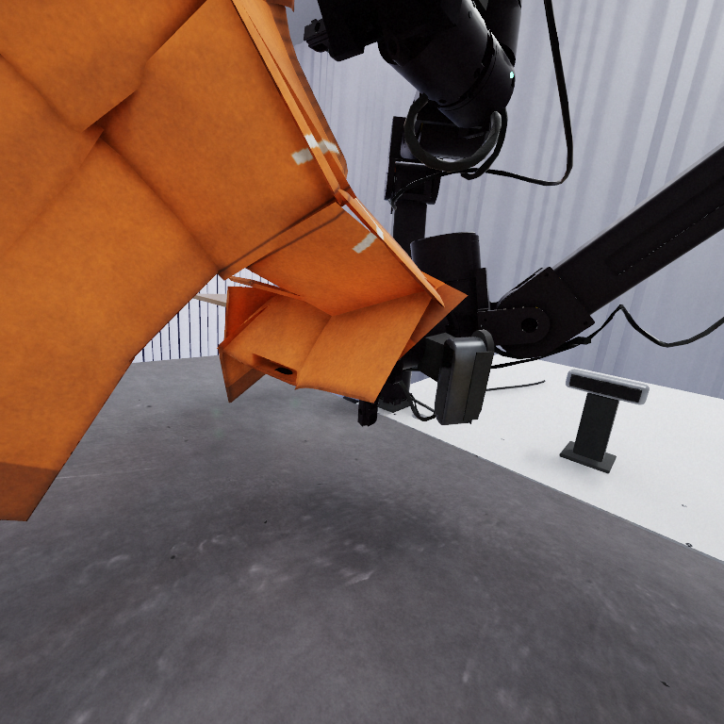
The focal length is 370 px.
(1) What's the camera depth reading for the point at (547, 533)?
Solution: Looks like 13.9 in.
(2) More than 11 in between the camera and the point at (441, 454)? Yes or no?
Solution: Yes
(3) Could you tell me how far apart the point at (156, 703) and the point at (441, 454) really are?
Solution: Roughly 14.5 in.
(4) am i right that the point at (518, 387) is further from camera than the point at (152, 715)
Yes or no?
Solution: Yes
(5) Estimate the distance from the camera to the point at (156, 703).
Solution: 7.6 in.
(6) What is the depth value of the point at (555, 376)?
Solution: 36.1 in, roughly.
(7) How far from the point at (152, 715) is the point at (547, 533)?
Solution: Close to 13.0 in.
